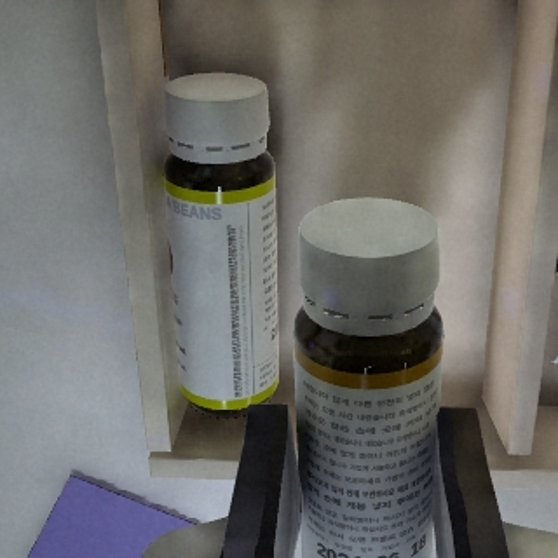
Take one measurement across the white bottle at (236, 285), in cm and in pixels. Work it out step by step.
Actual size ~ 2.3 cm
Edges: (172, 287), (277, 284)
Apparent size = sqrt((277 - 172)**2 + (287 - 284)**2) = 105 px
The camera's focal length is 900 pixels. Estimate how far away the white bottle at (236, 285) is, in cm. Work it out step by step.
Distance = focal length * actual size / apparent size = 900 * 2.3 / 105 = 19.7 cm
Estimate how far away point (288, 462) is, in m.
0.139
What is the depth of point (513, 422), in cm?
21.2
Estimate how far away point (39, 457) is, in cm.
25.3
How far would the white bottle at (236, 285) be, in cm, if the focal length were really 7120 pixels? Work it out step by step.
Distance = focal length * actual size / apparent size = 7120 * 2.3 / 105 = 156.0 cm
